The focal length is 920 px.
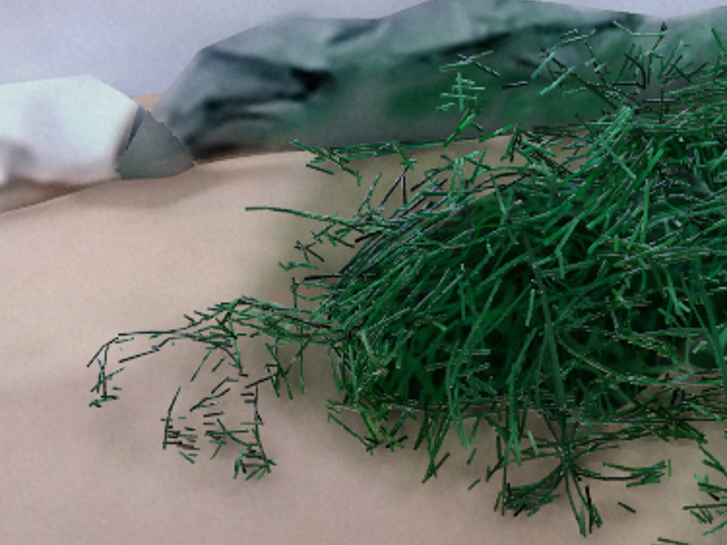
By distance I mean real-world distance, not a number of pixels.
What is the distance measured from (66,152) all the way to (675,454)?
362 mm

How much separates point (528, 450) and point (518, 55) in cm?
26.5

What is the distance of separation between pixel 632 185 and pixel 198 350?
0.221 m

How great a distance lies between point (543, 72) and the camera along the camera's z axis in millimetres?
543

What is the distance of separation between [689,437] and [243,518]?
0.188m

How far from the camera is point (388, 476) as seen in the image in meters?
0.400

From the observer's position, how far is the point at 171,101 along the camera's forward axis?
0.534 m

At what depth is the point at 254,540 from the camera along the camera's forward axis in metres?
0.388

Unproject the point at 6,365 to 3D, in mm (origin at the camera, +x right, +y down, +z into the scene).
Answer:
(-153, 40, 468)

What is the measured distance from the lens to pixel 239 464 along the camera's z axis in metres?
0.399

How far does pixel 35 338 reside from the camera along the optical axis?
0.479 metres

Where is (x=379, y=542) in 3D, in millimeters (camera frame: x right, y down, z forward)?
(9, 106, 379)

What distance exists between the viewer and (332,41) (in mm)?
544

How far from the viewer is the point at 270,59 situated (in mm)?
549

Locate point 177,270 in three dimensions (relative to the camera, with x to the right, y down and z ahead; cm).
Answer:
(-8.9, -0.2, 50.4)

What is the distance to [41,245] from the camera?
0.526 metres

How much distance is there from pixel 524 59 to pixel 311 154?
0.139m

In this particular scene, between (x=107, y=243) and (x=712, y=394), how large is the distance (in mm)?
319
